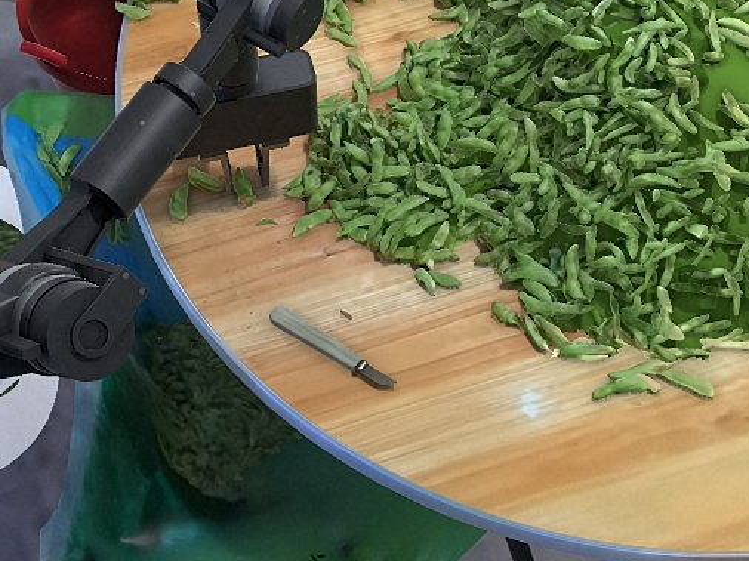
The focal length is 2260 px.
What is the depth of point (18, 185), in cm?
231.5
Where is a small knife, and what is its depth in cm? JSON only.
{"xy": [320, 338], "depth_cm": 207.6}
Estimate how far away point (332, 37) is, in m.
2.310
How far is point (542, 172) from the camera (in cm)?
212.5
